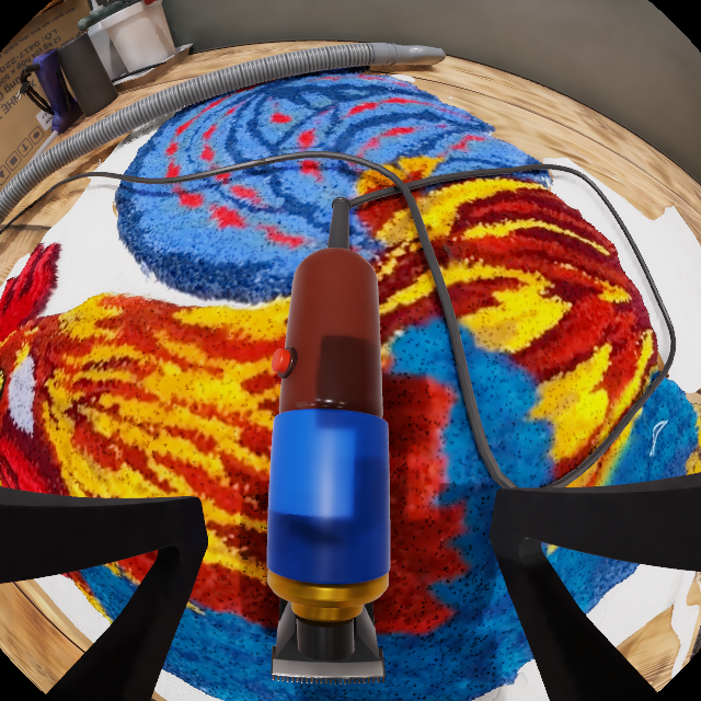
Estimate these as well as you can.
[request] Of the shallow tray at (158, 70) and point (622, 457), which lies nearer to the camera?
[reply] point (622, 457)
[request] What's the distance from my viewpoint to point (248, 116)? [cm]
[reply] 24.4 cm
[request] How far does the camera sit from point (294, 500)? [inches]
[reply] 3.5 in
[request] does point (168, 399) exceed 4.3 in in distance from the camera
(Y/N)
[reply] Y
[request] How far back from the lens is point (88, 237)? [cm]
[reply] 20.4 cm
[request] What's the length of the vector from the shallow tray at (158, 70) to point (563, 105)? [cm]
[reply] 69.5 cm
